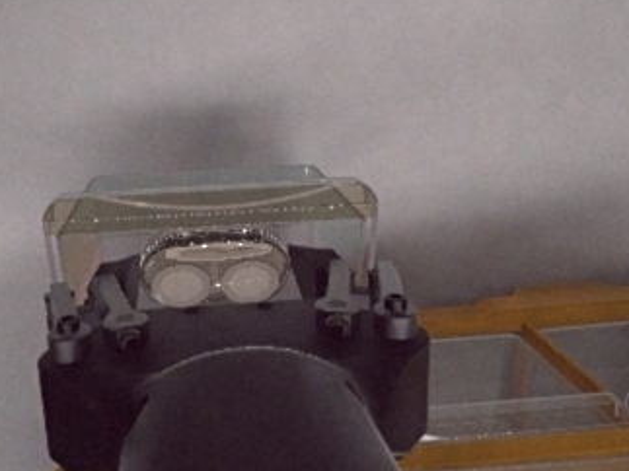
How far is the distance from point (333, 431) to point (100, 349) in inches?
2.61

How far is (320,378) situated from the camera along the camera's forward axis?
0.09m

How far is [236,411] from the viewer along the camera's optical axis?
0.247ft

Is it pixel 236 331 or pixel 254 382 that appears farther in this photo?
pixel 236 331

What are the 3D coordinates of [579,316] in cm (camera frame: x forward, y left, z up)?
(33.9, -14.8, -4.6)

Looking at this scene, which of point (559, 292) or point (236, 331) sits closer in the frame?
point (236, 331)

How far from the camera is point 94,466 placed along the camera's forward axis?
0.10 meters

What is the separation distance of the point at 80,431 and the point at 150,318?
0.117 feet

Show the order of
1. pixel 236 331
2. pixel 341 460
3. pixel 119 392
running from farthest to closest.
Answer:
1. pixel 236 331
2. pixel 119 392
3. pixel 341 460

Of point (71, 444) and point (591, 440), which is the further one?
point (591, 440)

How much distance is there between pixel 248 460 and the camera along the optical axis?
66mm

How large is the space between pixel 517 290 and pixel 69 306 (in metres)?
0.29

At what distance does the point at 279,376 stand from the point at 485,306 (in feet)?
0.88

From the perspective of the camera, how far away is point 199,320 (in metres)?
0.13

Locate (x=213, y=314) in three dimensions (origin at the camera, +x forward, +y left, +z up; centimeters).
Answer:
(13.7, 2.8, -2.2)

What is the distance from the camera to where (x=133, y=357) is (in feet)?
0.37

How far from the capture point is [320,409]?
0.262 ft

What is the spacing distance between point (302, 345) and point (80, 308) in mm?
79

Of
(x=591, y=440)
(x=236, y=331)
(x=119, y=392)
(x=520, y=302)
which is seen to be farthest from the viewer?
(x=520, y=302)

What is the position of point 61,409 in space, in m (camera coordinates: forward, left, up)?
(0.105, 0.056, -0.039)

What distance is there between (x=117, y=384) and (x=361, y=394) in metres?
0.05

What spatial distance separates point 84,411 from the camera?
101 mm

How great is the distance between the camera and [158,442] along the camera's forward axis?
0.07 m
